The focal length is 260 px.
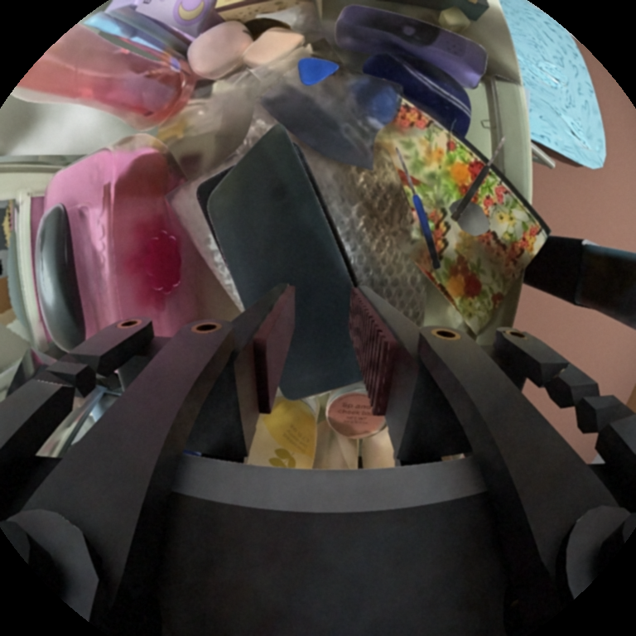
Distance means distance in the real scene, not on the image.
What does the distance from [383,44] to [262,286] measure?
0.190 metres

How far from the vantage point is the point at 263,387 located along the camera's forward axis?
2.39 inches

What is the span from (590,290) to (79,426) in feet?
3.058

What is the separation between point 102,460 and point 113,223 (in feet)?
0.562

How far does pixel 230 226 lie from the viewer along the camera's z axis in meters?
0.132

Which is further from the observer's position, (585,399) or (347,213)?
(347,213)

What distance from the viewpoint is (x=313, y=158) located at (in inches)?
5.34

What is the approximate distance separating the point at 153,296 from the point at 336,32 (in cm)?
23.3

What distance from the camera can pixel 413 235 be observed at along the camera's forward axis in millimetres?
153

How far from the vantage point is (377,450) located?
177mm

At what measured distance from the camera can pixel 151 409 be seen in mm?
22

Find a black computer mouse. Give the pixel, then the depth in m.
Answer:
(62, 272), 0.113 m

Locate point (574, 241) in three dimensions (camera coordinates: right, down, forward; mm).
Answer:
(600, -179, 386)

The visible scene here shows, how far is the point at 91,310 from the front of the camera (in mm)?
132

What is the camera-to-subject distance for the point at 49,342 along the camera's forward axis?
0.153 m

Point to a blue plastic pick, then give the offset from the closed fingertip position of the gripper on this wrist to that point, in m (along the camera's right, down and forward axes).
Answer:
(310,69), offset (-0.006, -0.149, -0.015)

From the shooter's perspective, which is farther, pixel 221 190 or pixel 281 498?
pixel 221 190

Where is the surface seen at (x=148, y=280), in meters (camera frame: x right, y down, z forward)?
(-0.118, -0.026, 0.155)
